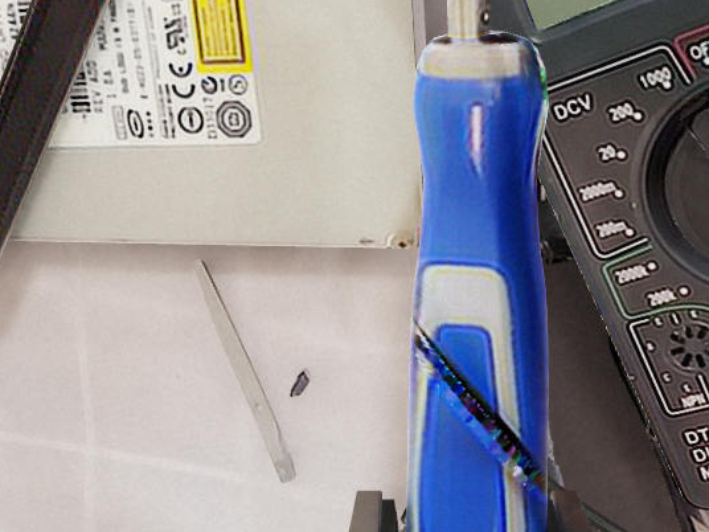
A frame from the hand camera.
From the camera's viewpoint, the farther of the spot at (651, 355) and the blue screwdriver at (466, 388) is the spot at (651, 355).
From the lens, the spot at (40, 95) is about 23.2 cm away.
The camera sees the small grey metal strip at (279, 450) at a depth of 27.0 cm.
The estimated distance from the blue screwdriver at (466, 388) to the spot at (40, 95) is 12.5 cm.
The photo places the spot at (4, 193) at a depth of 24.4 cm.
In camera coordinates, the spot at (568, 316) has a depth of 22.8 cm.
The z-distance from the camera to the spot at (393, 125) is 22.1 cm.
